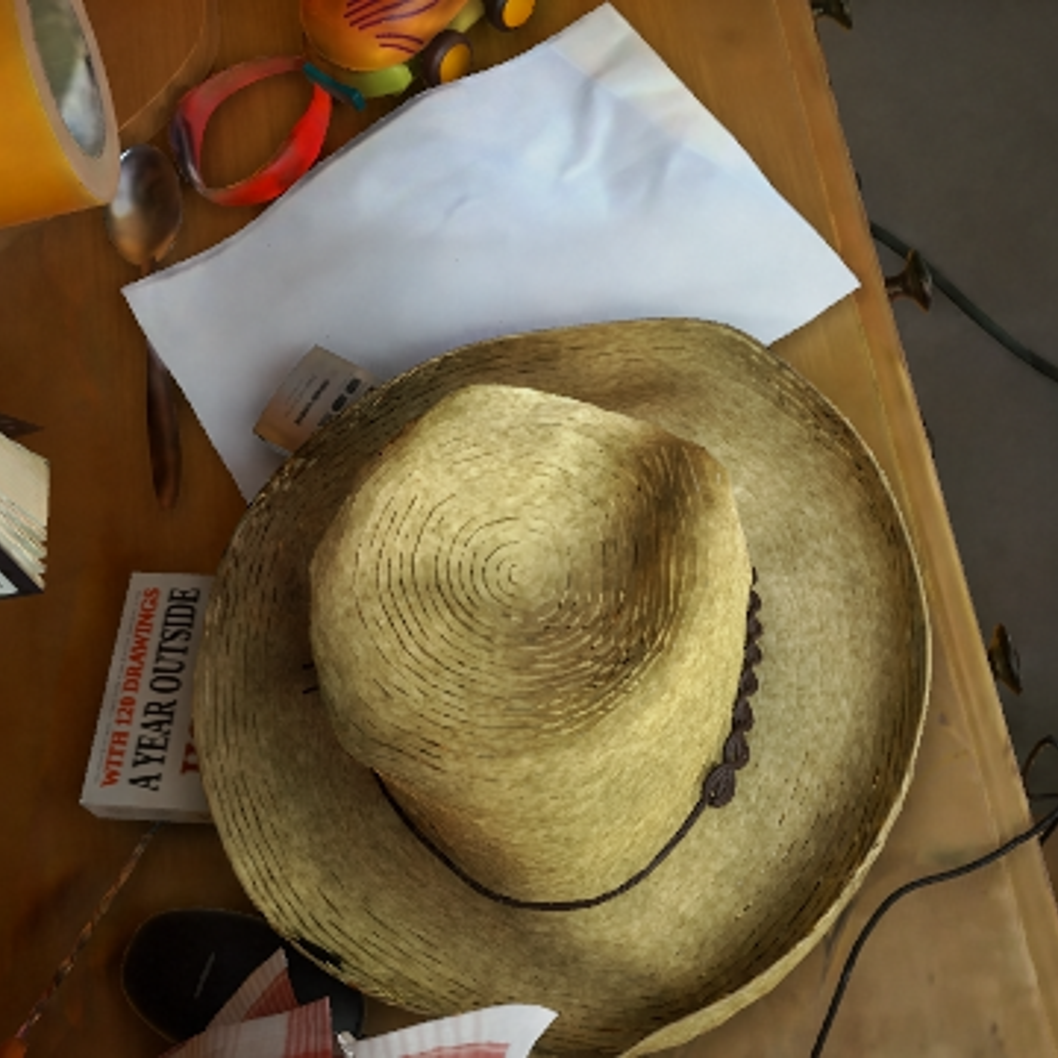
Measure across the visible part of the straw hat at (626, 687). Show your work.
Physical size ≈ 29.6 cm
Opposite edges: (194, 687), (928, 687)
Size in pixels = 928 − 194 = 734 px
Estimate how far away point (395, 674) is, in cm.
74.4
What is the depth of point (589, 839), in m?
0.756
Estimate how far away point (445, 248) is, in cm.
98.4
